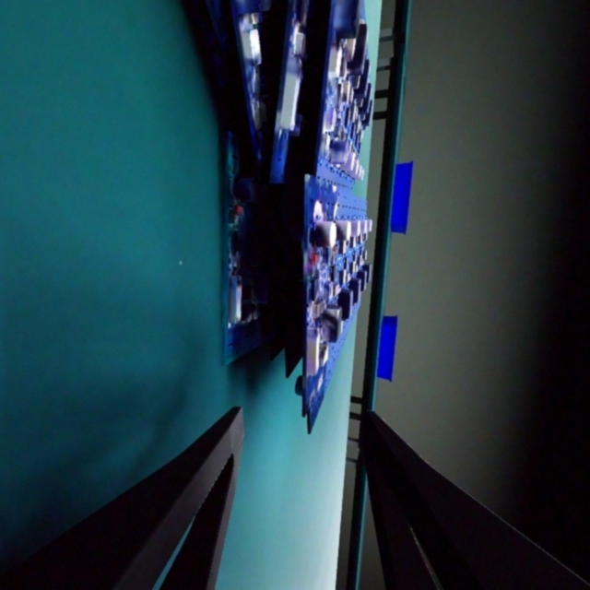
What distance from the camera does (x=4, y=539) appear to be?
0.062 meters

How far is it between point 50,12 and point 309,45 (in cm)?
9.3

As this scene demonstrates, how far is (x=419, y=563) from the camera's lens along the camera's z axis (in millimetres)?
74

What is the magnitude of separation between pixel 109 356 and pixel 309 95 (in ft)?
0.413

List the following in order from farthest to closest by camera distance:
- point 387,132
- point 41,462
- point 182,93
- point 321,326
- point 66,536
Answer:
point 387,132 > point 321,326 > point 182,93 > point 41,462 > point 66,536

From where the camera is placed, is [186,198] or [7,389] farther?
[186,198]

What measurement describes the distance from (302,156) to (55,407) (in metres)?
0.142

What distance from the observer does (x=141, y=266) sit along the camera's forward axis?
0.089 metres

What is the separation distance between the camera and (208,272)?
0.399 ft

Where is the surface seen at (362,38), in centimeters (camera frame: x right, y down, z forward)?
(3.1, -11.8, 13.4)

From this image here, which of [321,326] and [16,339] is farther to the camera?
[321,326]

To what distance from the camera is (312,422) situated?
15.6cm

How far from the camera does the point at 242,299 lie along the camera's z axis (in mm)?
146

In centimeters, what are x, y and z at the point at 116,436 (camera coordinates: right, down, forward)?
(-5.3, 4.2, 8.7)

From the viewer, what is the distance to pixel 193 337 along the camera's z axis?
0.116m

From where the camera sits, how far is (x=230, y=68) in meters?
0.120
